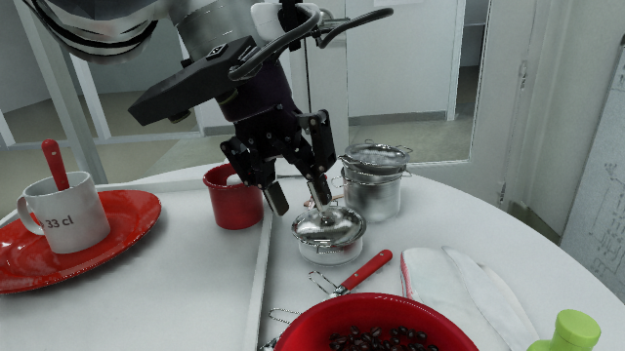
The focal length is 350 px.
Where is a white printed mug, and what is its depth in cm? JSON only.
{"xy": [69, 226], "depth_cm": 49.0}
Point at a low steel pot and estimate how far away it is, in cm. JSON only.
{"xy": [349, 250], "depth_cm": 44.1}
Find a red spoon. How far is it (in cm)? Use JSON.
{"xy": [58, 174], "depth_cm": 45.5}
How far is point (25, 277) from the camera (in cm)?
44.7
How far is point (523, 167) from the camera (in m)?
1.668
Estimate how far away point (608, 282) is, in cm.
117.8
